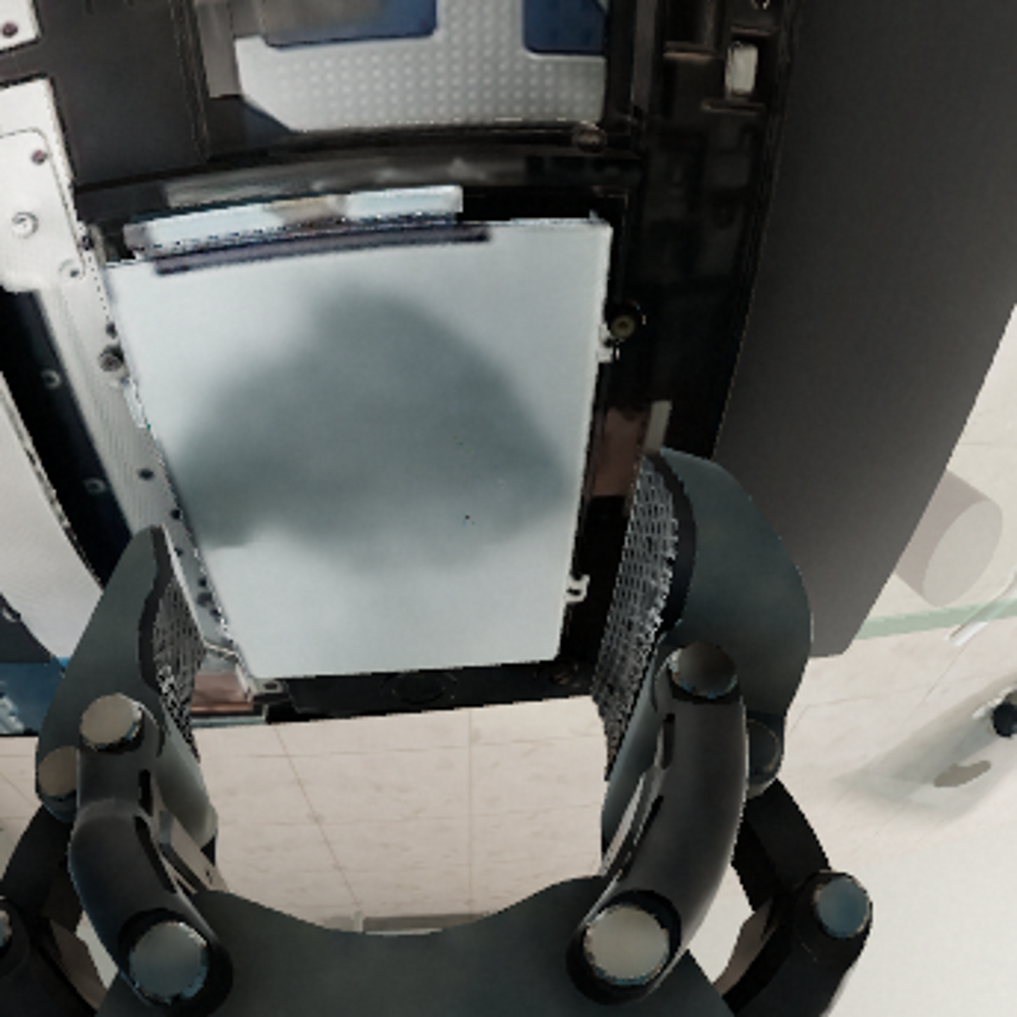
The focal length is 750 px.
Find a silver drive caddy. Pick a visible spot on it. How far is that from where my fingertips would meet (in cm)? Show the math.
Where the fingertips would meet: at (399, 509), depth ≈ 13.3 cm
Silver drive caddy: at (440, 449), depth ≈ 12.3 cm
Forward = object depth − fingertip depth = 12.3 − 13.3 = -1.0 cm
Right of the fingertips ≈ 0.7 cm
Down from the fingertips ≈ -0.9 cm
Straight-line distance = √(forward² + right² + down²) = √((-1.0)² + 0.7² + (-0.9)²) = 1.5 cm
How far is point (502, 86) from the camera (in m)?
0.086
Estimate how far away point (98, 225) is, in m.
0.096
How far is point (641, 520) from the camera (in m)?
0.102
